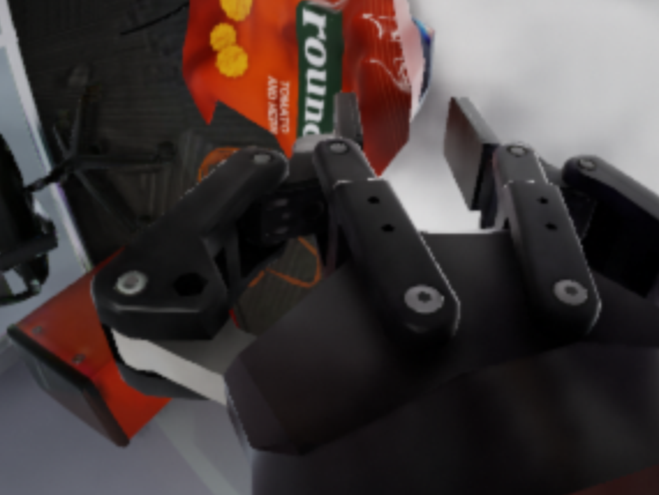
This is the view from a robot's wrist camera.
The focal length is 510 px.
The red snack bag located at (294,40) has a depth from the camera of 207 millimetres.
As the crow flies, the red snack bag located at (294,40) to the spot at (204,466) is 1505 millimetres.
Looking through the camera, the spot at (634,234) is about 108 millimetres away.
